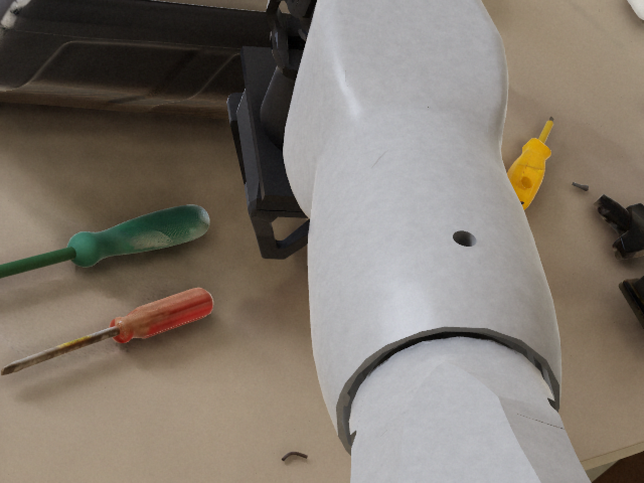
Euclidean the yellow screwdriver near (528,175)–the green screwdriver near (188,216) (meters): 0.32
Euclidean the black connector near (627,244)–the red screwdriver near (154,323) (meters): 0.45
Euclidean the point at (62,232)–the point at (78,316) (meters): 0.06
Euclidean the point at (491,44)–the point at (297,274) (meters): 0.39
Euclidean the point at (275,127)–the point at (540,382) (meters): 0.38
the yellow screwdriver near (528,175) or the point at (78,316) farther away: yellow screwdriver near (528,175)
